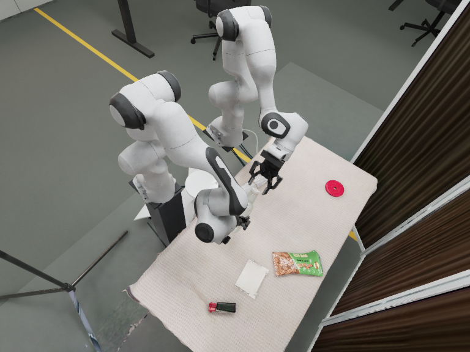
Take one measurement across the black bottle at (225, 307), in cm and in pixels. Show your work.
Real size: about 7.9 cm
Edges: (215, 307), (235, 308)
Apparent size = sqrt((235 - 215)^2 + (308 - 307)^2) = 20 px
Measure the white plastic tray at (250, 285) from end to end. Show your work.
Real size: about 13.4 cm
Edges: (244, 292), (259, 264)
Apparent size = sqrt((259 - 244)^2 + (292 - 264)^2) = 32 px
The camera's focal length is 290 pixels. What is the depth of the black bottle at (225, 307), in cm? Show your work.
Depth = focal length * real size / apparent size = 290 * 7.9 / 20 = 114.5 cm
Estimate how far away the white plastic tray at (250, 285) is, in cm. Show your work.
Depth = focal length * real size / apparent size = 290 * 13.4 / 32 = 121.4 cm
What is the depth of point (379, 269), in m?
1.497
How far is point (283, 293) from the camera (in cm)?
120.7
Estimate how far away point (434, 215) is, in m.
1.327
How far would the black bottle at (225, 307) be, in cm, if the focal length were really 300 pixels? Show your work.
Depth = focal length * real size / apparent size = 300 * 7.9 / 20 = 118.5 cm
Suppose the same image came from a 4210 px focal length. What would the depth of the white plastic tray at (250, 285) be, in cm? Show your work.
Depth = focal length * real size / apparent size = 4210 * 13.4 / 32 = 1762.9 cm
